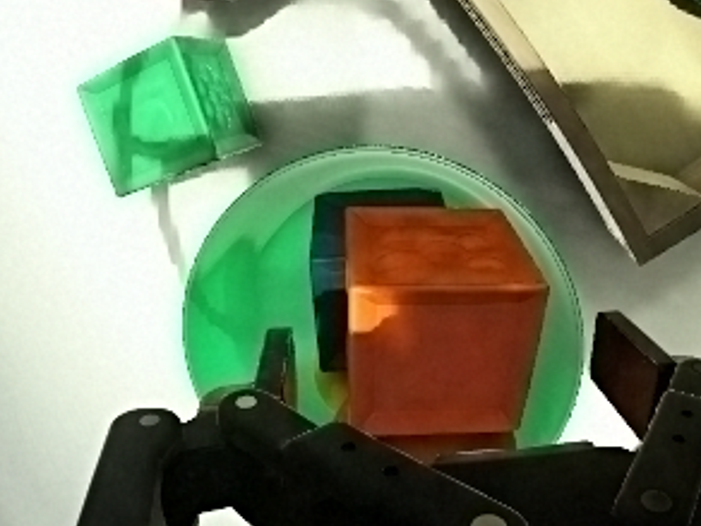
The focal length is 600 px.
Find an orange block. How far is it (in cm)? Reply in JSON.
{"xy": [483, 308], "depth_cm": 15.9}
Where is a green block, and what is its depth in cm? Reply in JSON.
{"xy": [142, 123], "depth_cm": 23.5}
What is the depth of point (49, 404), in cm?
38.4
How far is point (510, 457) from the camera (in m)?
0.097
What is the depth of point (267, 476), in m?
0.117
